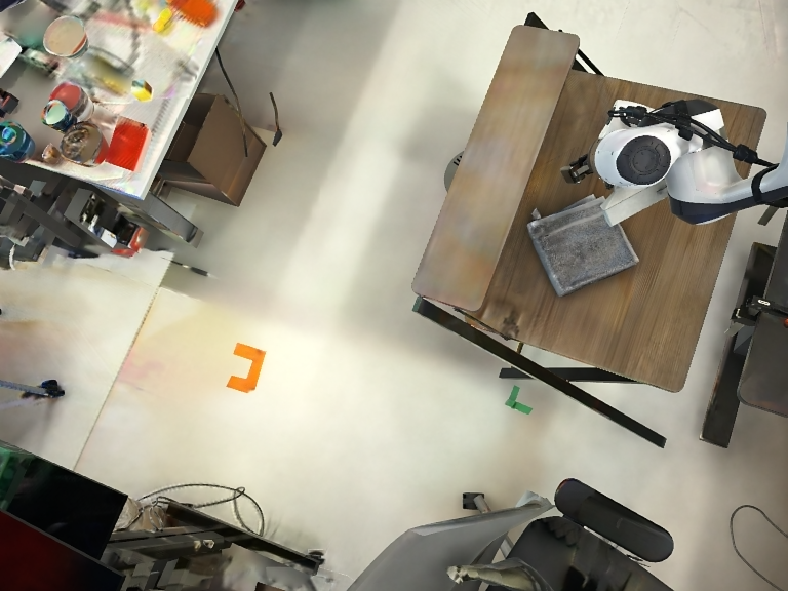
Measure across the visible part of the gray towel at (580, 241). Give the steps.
Physical span ≈ 17.2 cm
Opposite edges: (564, 208), (599, 281)
Span in pixels = sqrt((599 - 564)^2 + (281 - 208)^2) = 81 px
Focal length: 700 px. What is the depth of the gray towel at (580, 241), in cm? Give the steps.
Depth = focal length * physical span / span in pixels = 700 * 17.2 / 81 = 148.6 cm
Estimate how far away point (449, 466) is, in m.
2.08
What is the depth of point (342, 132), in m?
2.48
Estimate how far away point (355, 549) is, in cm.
207.5
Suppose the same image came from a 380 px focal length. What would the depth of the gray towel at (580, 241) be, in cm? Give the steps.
Depth = focal length * physical span / span in pixels = 380 * 17.2 / 81 = 80.7 cm
